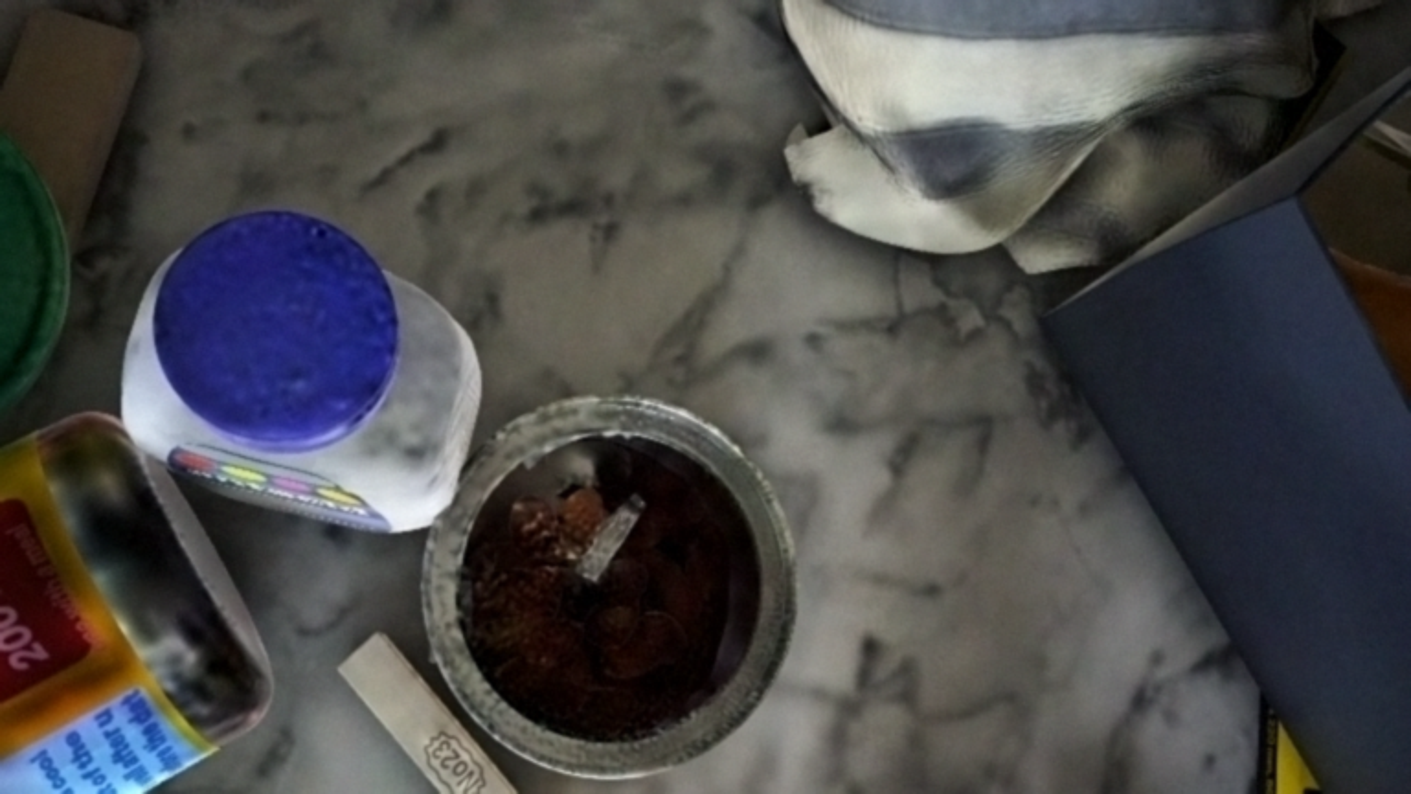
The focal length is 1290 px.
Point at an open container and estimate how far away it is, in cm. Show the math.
Pixel: (700, 723)
Edges: (518, 754), (703, 420)
Apparent size = √((703 - 518)² + (754 - 420)²) = 382 px
True size ≈ 8.6 cm
Depth = focal length × true size / apparent size = 1290 × 8.6 / 382 = 29.0 cm
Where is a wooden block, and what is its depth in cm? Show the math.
Pixel: (395, 708)
Edges: (404, 748), (448, 711)
Apparent size = √((448 - 404)² + (748 - 711)²) = 57 px
True size ≈ 1.3 cm
Depth = focal length × true size / apparent size = 1290 × 1.3 / 57 = 29.4 cm
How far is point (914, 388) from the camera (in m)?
0.382
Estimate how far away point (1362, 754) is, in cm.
35.4
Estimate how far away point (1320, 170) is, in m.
0.284
